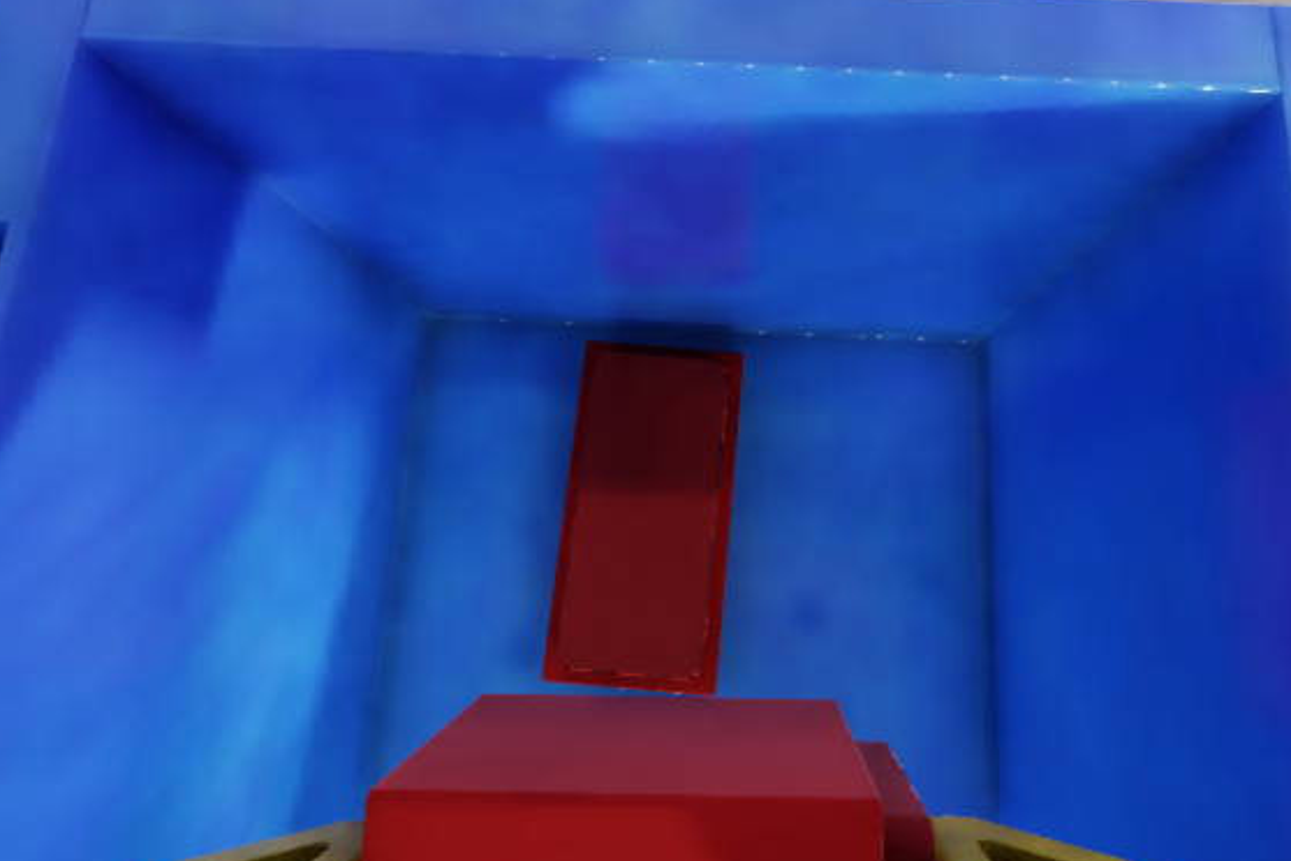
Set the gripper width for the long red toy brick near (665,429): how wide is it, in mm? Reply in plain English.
Close to 32 mm.
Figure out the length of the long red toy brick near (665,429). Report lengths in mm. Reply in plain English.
About 64 mm, I think.
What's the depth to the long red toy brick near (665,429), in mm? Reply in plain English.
Somewhere near 173 mm.
